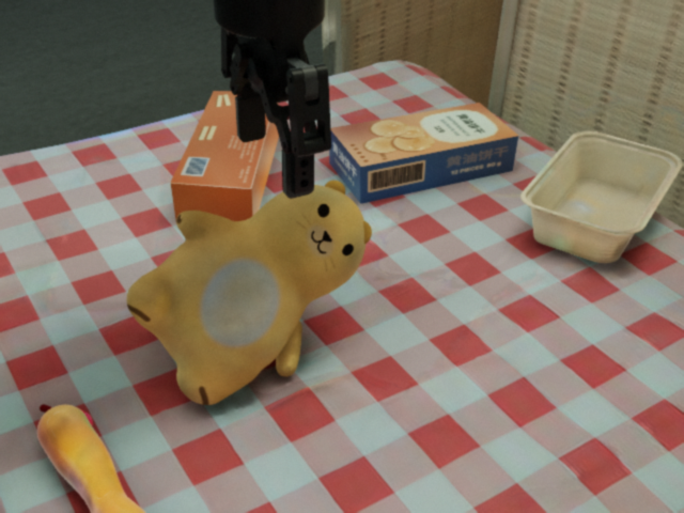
In the comparison between the beige empty food container at (597, 220) and the orange rubber chicken at (57, 429), the closer to the camera is the orange rubber chicken.
Taking depth into account, the orange rubber chicken at (57, 429) and the yellow plush toy at (208, 284) are 0.149 meters apart.
The point at (613, 216) is at a depth of 0.906 meters.
The distance separating the beige empty food container at (597, 220) and the point at (613, 216) is roughly 0.021 meters.
The estimated depth of the point at (25, 231) from the camera is 0.873 meters.
The distance separating the point at (563, 308) and the point at (131, 306) is roughly 0.390 meters.
Along the camera's viewing axis, the yellow plush toy at (208, 284) is 0.639 meters out.
The range from the camera to the point at (584, 197) is 0.936 meters.
